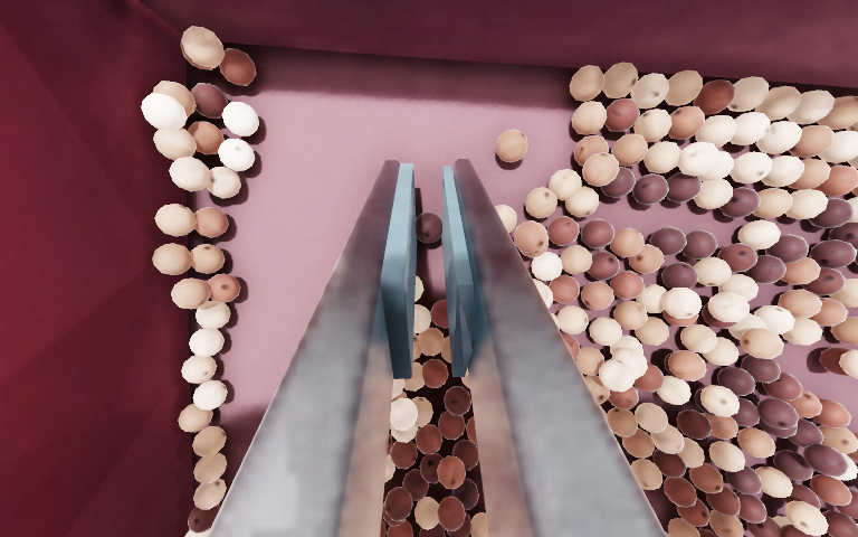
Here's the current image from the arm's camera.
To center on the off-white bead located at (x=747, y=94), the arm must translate right.
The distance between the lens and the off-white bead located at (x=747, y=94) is seventy-seven millimetres.
